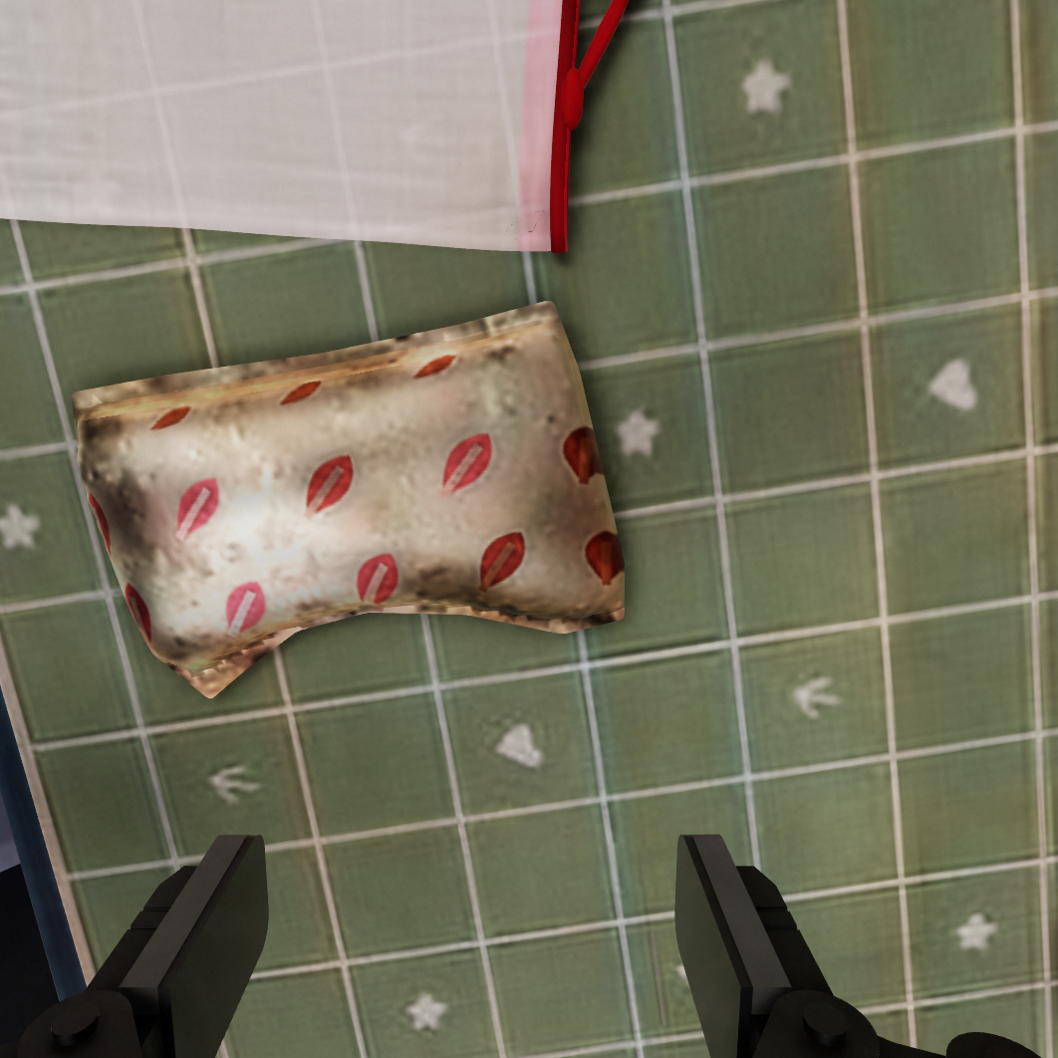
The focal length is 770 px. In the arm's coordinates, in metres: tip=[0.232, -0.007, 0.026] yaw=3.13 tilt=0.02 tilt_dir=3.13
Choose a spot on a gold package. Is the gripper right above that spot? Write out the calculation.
Gold package: pixel (495, 462)
Where the gripper would land: (484, 647)
Offset right in the picture ≈ 0.004 m
Offset up in the picture ≈ 0.064 m
Picture right, in the arm's axes = (cos(yaw), sin(yaw)) = (cos(3.13), sin(3.13)) = (-1.000, 0.012)
Picture up, in the arm's axes = (-sin(yaw), cos(yaw)) = (-0.012, -1.000)
Move = offset right · picture right + offset up · picture up = 0.004 · (-1.000, 0.012) + 0.064 · (-0.012, -1.000) = (-0.005, -0.064) m
Target = tip + move = (0.232, -0.007) + (-0.005, -0.064) = (0.227, -0.071) m
Length of the move = √((-0.005)² + (-0.064)²) = 0.064 m
Lined up (within 0.02 m)? 0.064 ≥ 0.02, so no
